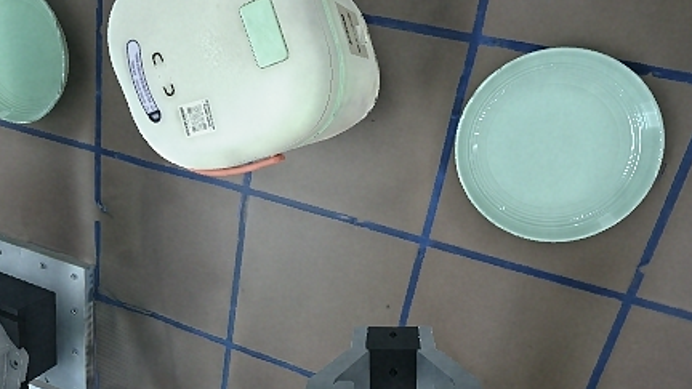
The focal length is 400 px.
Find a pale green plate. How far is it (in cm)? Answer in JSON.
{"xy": [580, 122], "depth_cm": 41.4}
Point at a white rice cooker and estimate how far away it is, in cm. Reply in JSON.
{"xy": [253, 58], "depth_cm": 29.0}
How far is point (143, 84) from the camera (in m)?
0.317
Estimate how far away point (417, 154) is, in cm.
46.9
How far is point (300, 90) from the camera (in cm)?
28.9
